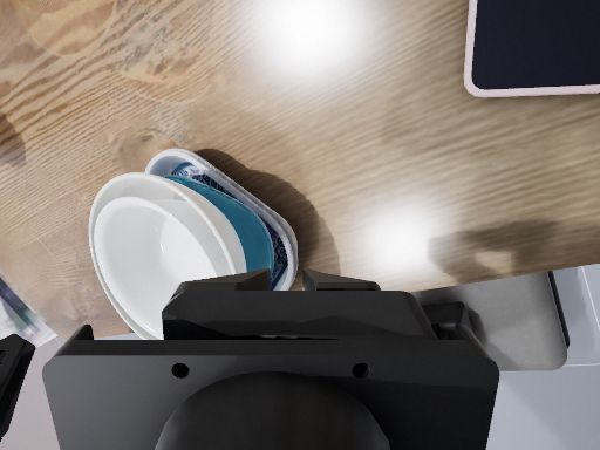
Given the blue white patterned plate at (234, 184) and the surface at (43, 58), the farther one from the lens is the surface at (43, 58).
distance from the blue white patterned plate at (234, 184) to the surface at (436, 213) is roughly fourteen centimetres
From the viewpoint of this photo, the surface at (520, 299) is seventy-nine centimetres away.
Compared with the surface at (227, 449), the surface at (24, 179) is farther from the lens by thirty-nine centimetres.
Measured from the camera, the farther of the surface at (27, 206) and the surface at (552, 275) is the surface at (552, 275).
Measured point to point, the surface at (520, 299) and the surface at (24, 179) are eighty-four centimetres apart.
